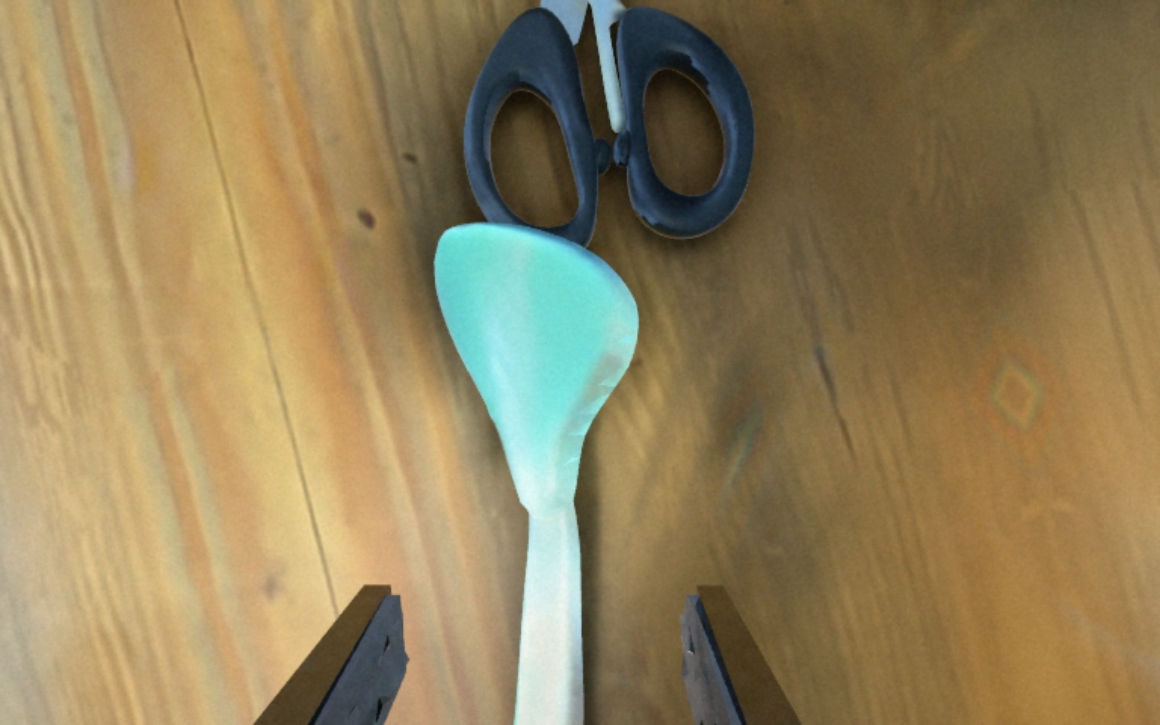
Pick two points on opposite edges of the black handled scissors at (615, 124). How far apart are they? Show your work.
Real size ~ 6.7 cm
Endpoints: (465, 124), (754, 124)
Size in the image = 754 - 465 = 289 px
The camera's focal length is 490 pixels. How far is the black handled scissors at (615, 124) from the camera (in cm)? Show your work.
Distance from the camera = focal length * real size / size in the image = 490 * 6.7 / 289 = 11.4 cm
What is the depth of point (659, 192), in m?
0.114
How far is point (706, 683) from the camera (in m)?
0.066
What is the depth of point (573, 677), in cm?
11.1
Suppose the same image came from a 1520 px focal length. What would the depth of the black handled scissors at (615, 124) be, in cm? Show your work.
Distance from the camera = focal length * real size / size in the image = 1520 * 6.7 / 289 = 35.2 cm
